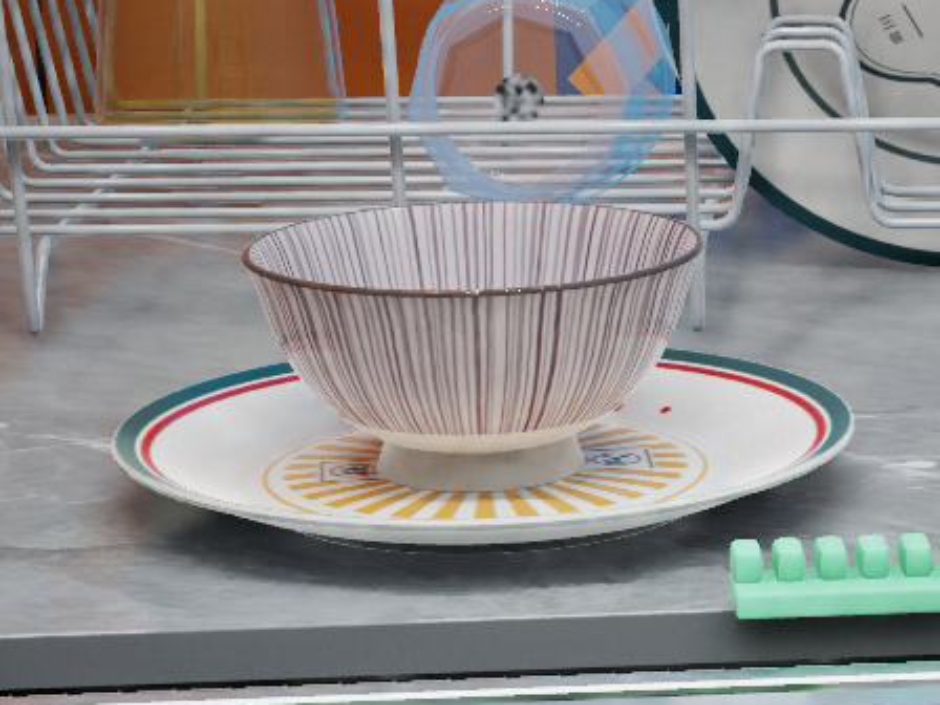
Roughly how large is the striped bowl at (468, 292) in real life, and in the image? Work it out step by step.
Actual span ≈ 9.1 cm
Edges: (279, 347), (665, 347)
Span in pixels = 665 − 279 = 386 px
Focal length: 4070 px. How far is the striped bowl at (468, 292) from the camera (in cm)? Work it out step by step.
Distance = focal length × actual span ÷ span in pixels = 4070 × 9.1 ÷ 386 = 96.0 cm
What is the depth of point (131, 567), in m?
0.94
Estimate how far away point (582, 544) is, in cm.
95.3
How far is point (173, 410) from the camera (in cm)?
102.2
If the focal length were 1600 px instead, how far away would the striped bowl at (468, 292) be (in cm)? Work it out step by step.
Distance = focal length × actual span ÷ span in pixels = 1600 × 9.1 ÷ 386 = 37.7 cm
